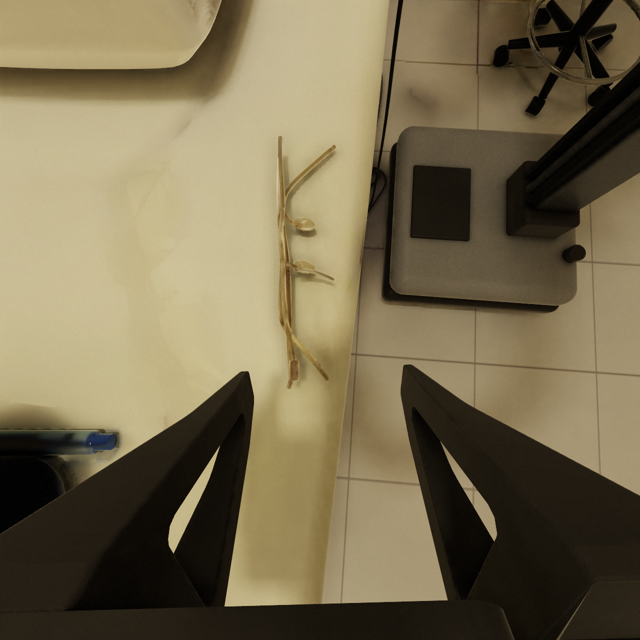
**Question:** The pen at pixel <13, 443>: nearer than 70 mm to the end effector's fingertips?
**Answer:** no

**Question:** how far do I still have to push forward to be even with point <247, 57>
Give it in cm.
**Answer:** Point <247, 57> is 16.0 cm ahead.

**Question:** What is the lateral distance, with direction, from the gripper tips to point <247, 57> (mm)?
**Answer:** 44 mm to the left or so.

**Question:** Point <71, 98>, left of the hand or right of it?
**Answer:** Left, no doubt.

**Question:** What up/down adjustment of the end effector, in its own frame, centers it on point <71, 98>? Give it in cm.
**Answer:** Shift 9.2 cm up.

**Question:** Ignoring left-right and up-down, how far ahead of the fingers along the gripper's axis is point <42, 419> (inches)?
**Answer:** 1.1 in along the approach axis.

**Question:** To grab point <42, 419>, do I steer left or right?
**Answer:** Should be left.

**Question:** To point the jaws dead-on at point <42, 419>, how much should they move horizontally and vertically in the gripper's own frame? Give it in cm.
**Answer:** Go 14.6 cm to the left and 5.2 cm down.

